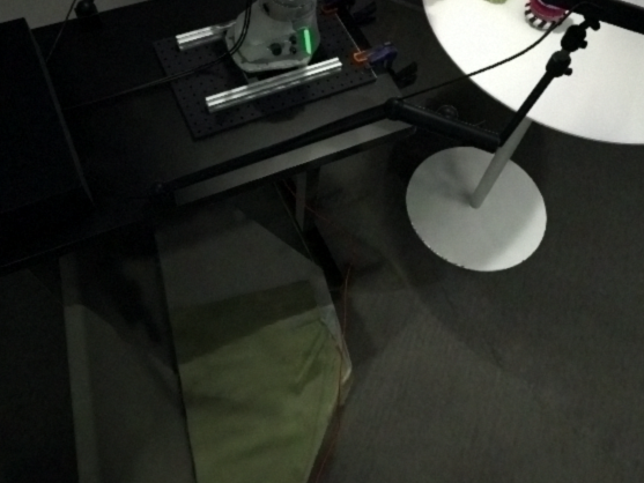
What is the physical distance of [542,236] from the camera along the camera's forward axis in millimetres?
2418

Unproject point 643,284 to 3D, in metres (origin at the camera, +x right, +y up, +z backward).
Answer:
(1.320, -0.178, -2.363)

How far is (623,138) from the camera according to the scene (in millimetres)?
1328

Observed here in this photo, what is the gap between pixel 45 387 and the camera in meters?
2.04

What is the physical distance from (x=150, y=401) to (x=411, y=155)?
5.178 ft

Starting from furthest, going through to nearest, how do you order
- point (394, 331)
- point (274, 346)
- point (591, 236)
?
point (591, 236) > point (394, 331) > point (274, 346)

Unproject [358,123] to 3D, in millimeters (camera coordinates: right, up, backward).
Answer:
(67, 212, -1045)

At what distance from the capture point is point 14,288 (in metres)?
2.19

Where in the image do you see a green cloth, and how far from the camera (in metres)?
[264,408], 1.605 metres

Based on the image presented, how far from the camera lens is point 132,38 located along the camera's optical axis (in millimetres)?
1429

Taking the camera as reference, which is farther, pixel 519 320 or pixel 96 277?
pixel 519 320

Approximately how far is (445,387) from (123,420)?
121.9 cm

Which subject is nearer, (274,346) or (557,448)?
(274,346)

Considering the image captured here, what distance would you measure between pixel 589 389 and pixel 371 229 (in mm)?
1026

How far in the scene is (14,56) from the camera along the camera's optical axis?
49.64 inches

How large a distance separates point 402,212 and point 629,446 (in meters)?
1.21

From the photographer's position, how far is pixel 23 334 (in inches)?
83.37

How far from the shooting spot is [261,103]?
4.414 feet
